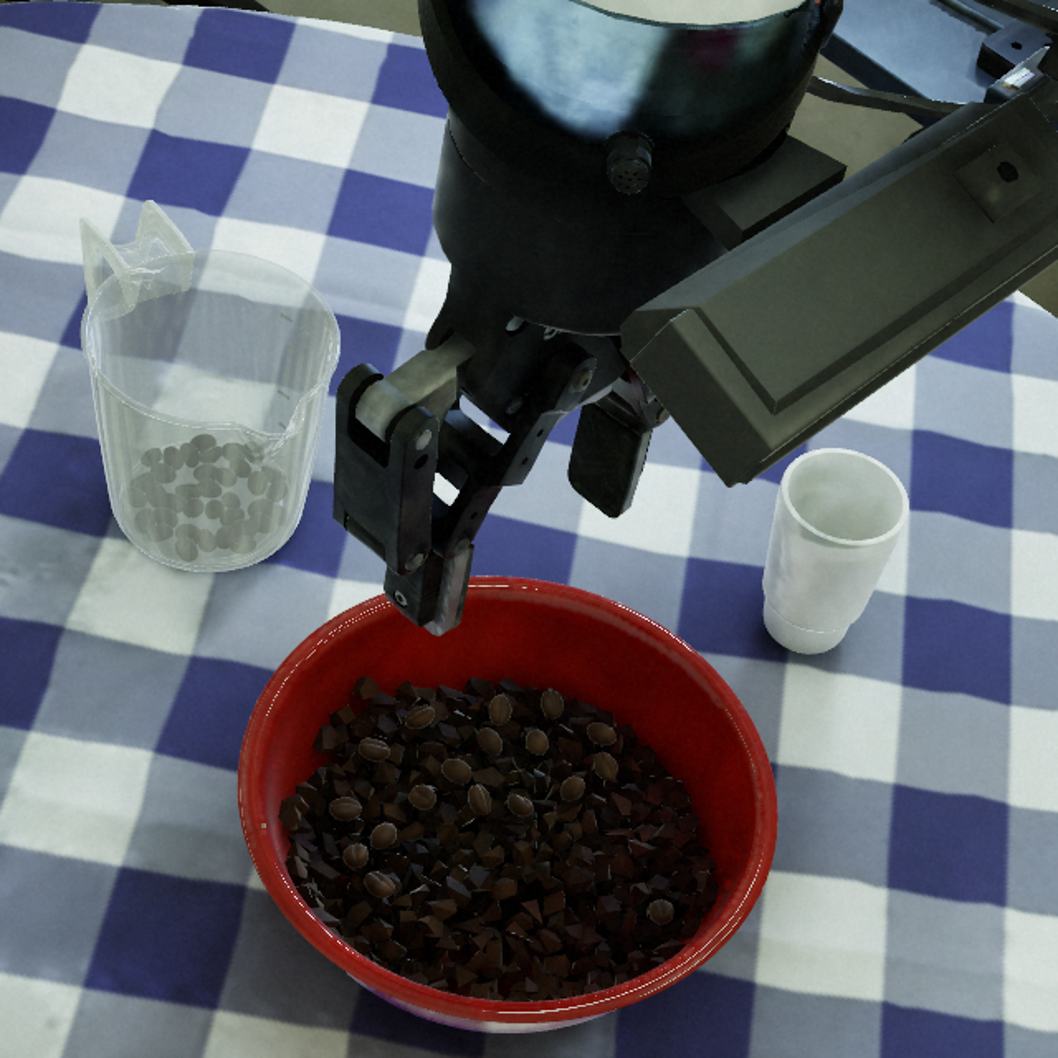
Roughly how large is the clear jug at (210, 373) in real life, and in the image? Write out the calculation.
True size ≈ 11.0 cm
Edge pixels: (209, 249), (214, 571)
Apparent size = √((214 − 209)² + (571 − 249)²) = 322 px
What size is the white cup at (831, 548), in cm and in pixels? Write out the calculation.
True size ≈ 7.6 cm
Edge pixels: (805, 652), (856, 451)
Apparent size = √((856 − 805)² + (652 − 451)²) = 207 px
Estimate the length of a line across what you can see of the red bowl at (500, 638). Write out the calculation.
True size ≈ 16.1 cm
Edge pixels: (249, 852), (766, 754)
Apparent size = √((766 − 249)² + (852 − 754)²) = 526 px
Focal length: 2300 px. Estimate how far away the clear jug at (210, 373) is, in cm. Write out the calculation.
Depth = focal length × true size ÷ apparent size = 2300 × 11.0 ÷ 322 = 78.6 cm
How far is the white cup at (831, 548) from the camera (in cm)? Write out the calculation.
Depth = focal length × true size ÷ apparent size = 2300 × 7.6 ÷ 207 = 84.4 cm
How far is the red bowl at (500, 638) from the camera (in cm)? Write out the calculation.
Depth = focal length × true size ÷ apparent size = 2300 × 16.1 ÷ 526 = 70.4 cm
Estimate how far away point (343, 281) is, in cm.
90.5
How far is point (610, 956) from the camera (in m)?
0.706
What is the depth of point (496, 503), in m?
0.844
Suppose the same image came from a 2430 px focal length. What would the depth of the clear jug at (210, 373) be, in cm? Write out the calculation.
Depth = focal length × true size ÷ apparent size = 2430 × 11.0 ÷ 322 = 83.0 cm
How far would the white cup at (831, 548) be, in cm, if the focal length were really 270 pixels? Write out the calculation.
Depth = focal length × true size ÷ apparent size = 270 × 7.6 ÷ 207 = 9.9 cm
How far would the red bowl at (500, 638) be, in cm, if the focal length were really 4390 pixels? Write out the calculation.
Depth = focal length × true size ÷ apparent size = 4390 × 16.1 ÷ 526 = 134.4 cm
